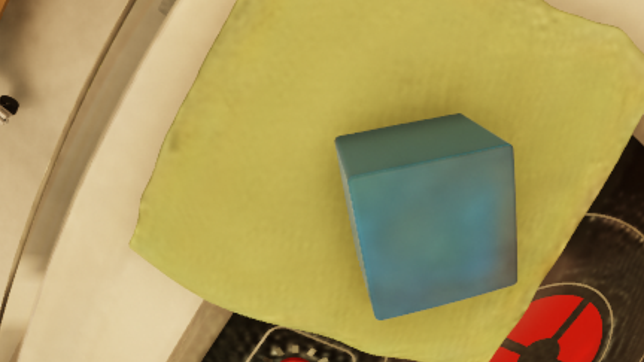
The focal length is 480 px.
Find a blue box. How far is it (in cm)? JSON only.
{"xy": [447, 186], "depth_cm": 8.3}
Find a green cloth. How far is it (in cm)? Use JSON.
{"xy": [439, 43], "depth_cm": 10.6}
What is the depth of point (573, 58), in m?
0.114
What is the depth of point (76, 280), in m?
0.115
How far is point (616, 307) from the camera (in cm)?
14.9
